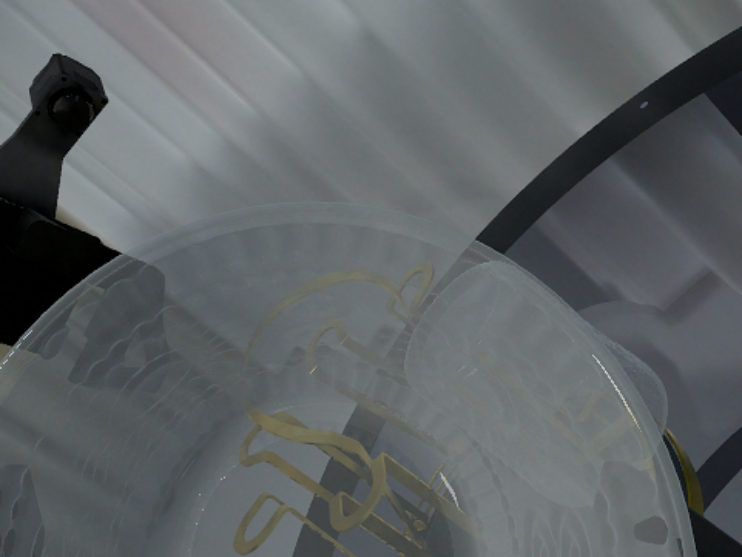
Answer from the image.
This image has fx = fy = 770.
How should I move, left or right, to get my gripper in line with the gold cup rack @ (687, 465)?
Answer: Right
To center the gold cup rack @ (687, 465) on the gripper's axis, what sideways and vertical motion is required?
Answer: Right: 7.4 inches, down: 8.4 inches
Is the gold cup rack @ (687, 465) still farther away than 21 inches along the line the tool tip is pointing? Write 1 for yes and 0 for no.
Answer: 0
